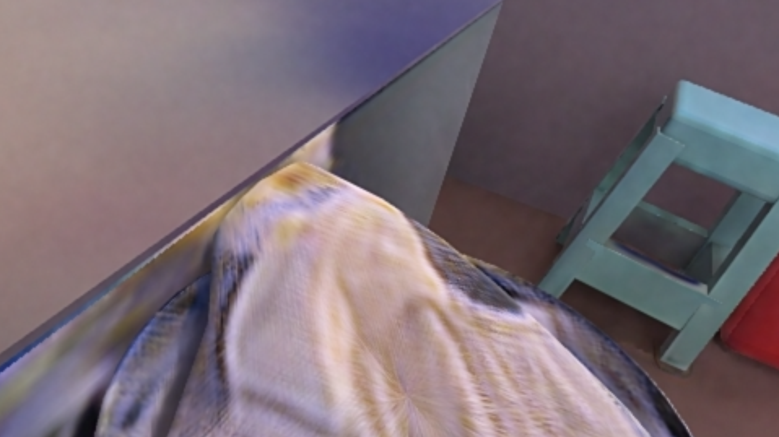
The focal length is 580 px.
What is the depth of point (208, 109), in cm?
35.3
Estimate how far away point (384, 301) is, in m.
0.266
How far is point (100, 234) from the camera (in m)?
0.243
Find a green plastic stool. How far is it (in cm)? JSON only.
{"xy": [774, 203], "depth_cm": 104.2}
